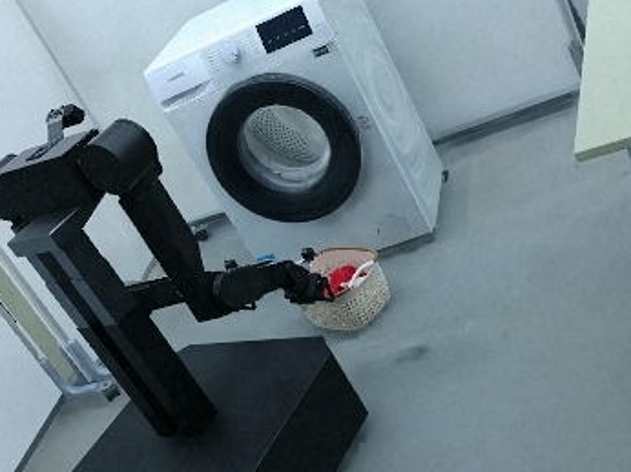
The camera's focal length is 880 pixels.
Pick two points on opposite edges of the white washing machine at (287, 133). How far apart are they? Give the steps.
Physical span ≈ 73.2 cm
Edge pixels: (201, 174), (401, 81)
Span in pixels = sqrt((401 - 201)^2 + (174 - 81)^2) = 221 px
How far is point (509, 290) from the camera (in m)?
2.400
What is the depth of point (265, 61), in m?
2.563
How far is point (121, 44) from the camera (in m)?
3.330
